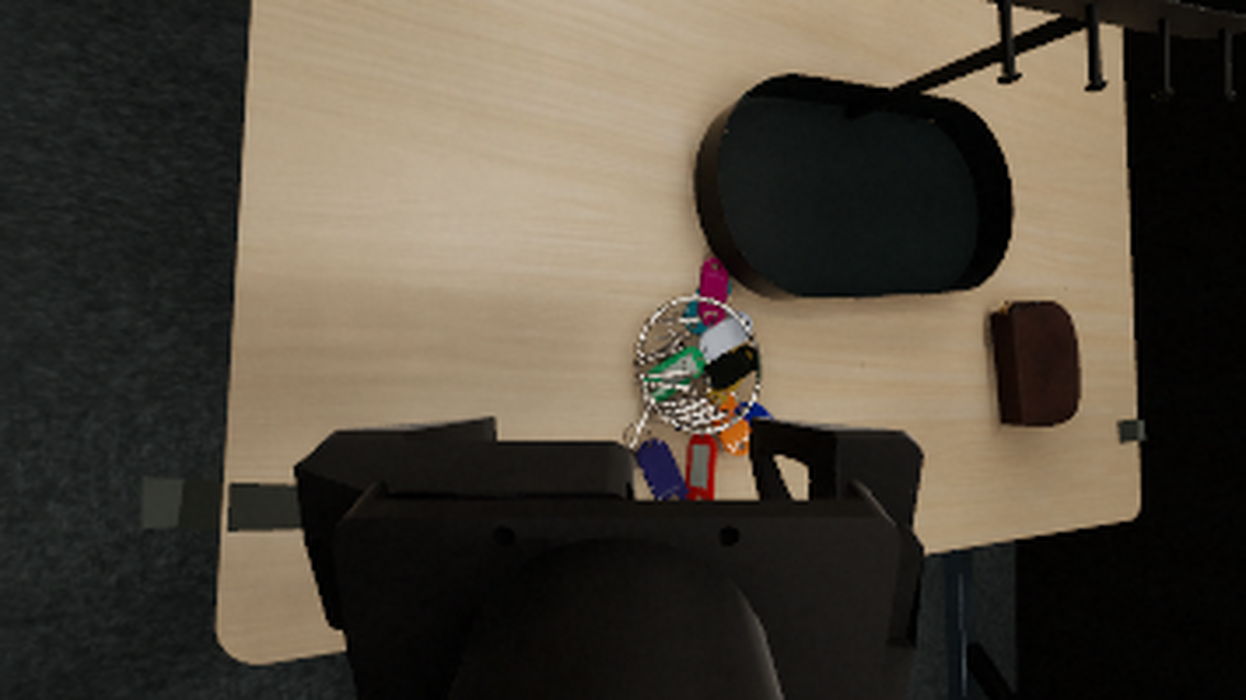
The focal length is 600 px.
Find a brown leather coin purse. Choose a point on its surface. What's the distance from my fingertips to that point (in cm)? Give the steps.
Where the fingertips would meet: at (623, 435), depth ~ 21.2 cm
Brown leather coin purse: at (1034, 358), depth ~ 50.5 cm
Forward = object depth - fingertip depth = 50.5 - 21.2 = 29.3 cm
Right of the fingertips ~ 34.6 cm
Down from the fingertips ~ -1.7 cm
Straight-line distance = sqrt(forward**2 + right**2 + down**2) = sqrt(29.3**2 + 34.6**2 + (-1.7)**2) = 45.4 cm
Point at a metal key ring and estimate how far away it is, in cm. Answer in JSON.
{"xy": [729, 425], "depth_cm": 38.2}
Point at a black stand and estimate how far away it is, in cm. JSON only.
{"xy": [922, 166], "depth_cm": 49.3}
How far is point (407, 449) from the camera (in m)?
0.128
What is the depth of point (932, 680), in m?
1.457
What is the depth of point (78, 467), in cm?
78.9
